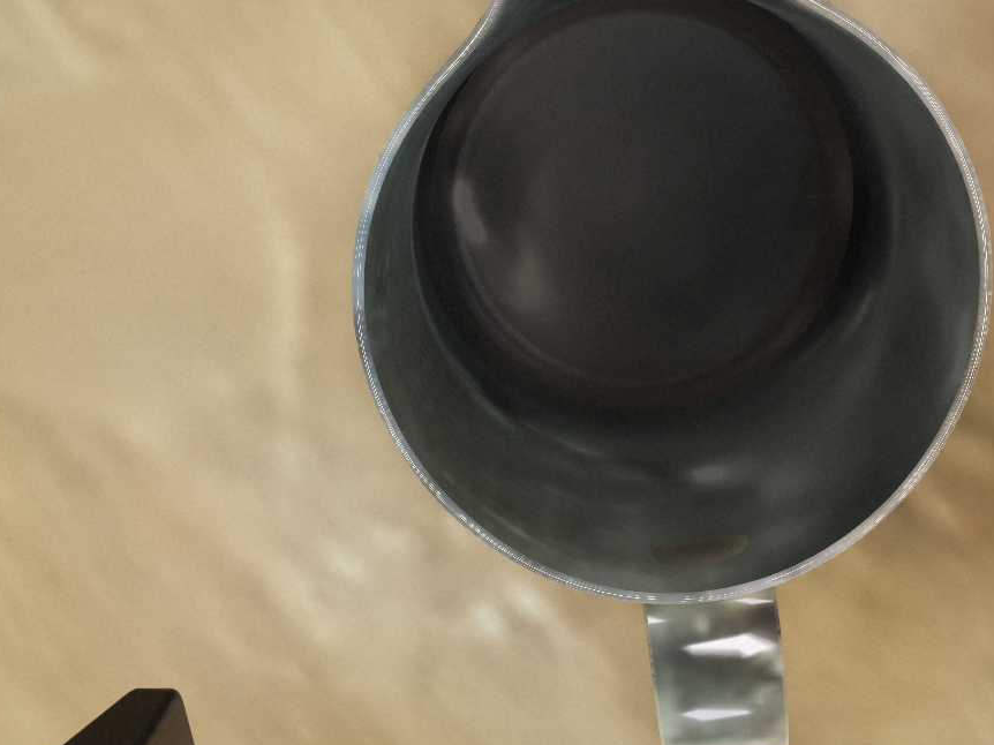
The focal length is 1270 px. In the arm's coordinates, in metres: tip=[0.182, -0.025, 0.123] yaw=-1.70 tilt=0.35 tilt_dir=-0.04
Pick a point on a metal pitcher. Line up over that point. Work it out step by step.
Metal pitcher: pixel (547, 278)
Going straight down, the gripper lands at: (637, 385)
Error right in the image ≈ -0.015 m
Error up in the image ≈ 0.018 m
Image right, in the arm's axes = (cos(yaw), sin(yaw)) = (cos(-1.70), sin(-1.70)) = (-0.129, -0.992)
Image up, in the arm's axes = (-sin(yaw), cos(yaw)) = (0.992, -0.129)
Move = error right × image right + error up × image up = -0.015 × (-0.129, -0.992) + 0.018 × (0.992, -0.129) = (0.020, 0.013) m
Goal = tip + move = (0.182, -0.025) + (0.020, 0.013) = (0.202, -0.012) m
Length of the move = √(0.020² + 0.013²) = 0.024 m
Lined up already (within 0.02 m)? 0.024 ≥ 0.02, so no
